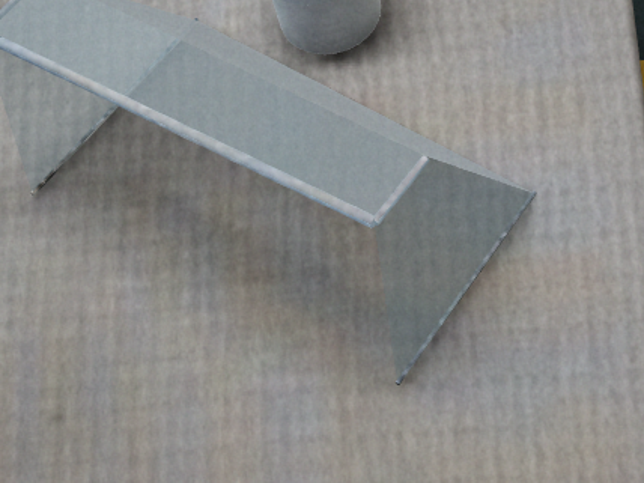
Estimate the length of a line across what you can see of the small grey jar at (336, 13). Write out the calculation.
True span ≈ 4.5 cm
Opposite edges: (281, 29), (380, 1)
Span in pixels = √((380 - 281)² + (29 - 1)²) = 103 px
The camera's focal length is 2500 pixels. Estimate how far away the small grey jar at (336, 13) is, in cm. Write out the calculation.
Distance = focal length · true span / span in pixels = 2500 · 4.5 / 103 = 109.2 cm
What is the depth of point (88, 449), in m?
1.002
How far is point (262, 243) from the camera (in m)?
1.048
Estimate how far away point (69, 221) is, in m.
1.067
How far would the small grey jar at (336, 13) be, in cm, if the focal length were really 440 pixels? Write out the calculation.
Distance = focal length · true span / span in pixels = 440 · 4.5 / 103 = 19.2 cm
